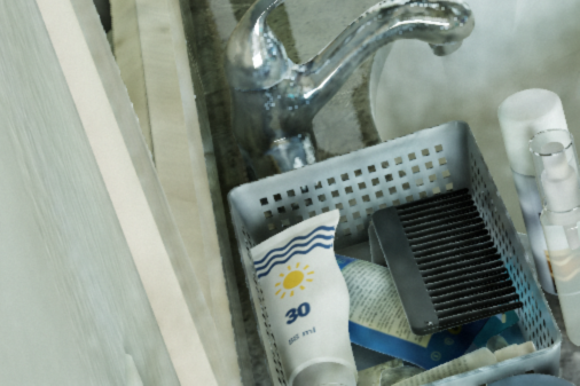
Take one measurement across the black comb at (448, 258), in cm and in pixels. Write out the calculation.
Actual size: about 6.2 cm
Endpoints: (392, 279), (494, 242)
Apparent size = sqrt((494 - 392)^2 + (279 - 242)^2) = 109 px
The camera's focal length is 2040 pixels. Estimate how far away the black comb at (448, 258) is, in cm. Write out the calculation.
Depth = focal length * actual size / apparent size = 2040 * 6.2 / 109 = 116.0 cm
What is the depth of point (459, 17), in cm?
129.1
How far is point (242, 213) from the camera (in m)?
1.209
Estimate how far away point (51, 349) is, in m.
0.624
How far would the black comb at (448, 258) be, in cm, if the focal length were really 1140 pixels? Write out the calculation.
Depth = focal length * actual size / apparent size = 1140 * 6.2 / 109 = 64.8 cm
